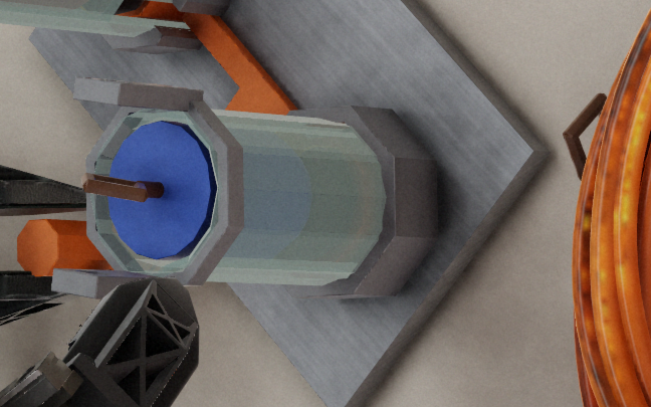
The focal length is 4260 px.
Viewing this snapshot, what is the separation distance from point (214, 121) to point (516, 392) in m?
0.120

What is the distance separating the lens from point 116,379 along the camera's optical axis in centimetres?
101.1

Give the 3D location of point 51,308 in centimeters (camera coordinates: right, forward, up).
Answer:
(-7.8, 121.7, -3.0)

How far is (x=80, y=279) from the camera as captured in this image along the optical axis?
3.611 feet

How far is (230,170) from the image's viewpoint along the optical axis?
1108 millimetres

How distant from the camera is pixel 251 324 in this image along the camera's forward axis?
1.225m

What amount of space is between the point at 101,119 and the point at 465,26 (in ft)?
0.426

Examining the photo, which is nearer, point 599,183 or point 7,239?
point 599,183

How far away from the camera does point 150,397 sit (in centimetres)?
100.8

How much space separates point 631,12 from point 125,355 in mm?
201

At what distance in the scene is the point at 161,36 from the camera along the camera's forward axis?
121.5 centimetres

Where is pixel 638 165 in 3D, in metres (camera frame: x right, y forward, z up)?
(0.076, 1.040, 0.009)

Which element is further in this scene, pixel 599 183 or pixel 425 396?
pixel 425 396

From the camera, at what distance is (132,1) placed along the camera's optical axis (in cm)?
120.9

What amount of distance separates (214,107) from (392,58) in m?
0.066

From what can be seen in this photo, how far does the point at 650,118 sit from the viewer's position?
103.9 cm

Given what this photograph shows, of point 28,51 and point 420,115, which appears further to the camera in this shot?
point 28,51
